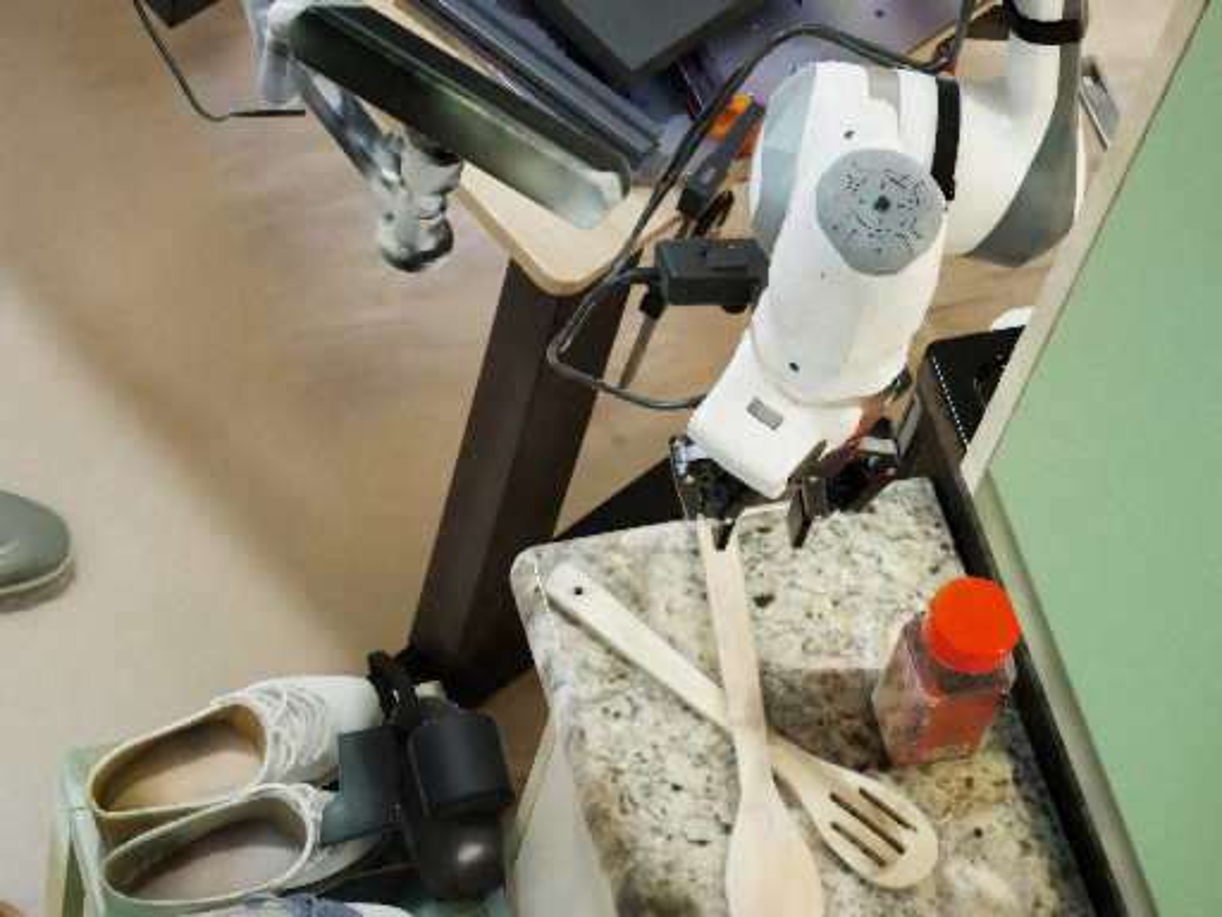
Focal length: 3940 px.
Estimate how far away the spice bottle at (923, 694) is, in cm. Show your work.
Physical size ≈ 7.3 cm
Opposite edges: (883, 674), (990, 728)
Apparent size = √((990 - 883)² + (728 - 674)²) = 120 px
Distance from the camera = focal length × physical size / apparent size = 3940 × 7.3 / 120 = 239.7 cm
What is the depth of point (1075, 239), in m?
1.686
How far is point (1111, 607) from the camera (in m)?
1.717
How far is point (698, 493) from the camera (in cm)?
229.4
